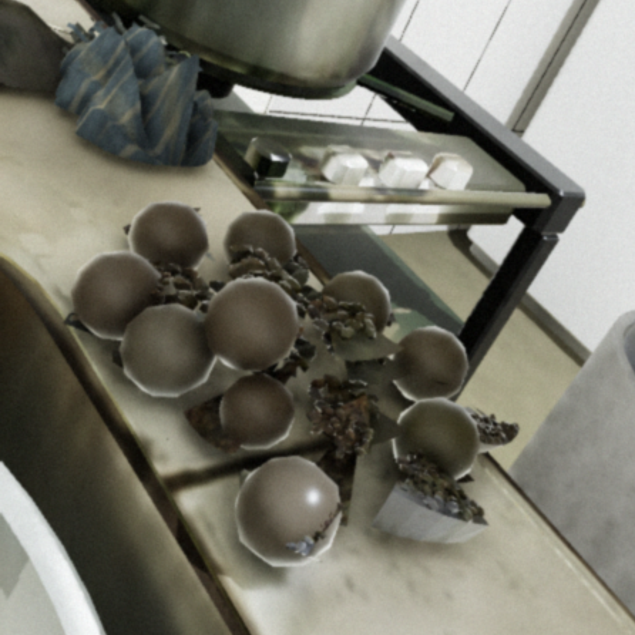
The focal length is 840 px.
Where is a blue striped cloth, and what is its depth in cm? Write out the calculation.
Position in the image: (100, 88)
Edge pixels: (62, 77), (211, 99)
Size in the image = √((211 - 62)² + (99 - 77)²) = 151 px
Real size ≈ 8.3 cm
Depth = focal length × real size / size in the image = 840 × 8.3 / 151 = 46.2 cm
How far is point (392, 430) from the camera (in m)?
0.34
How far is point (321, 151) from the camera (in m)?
0.78
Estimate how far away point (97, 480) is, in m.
0.31
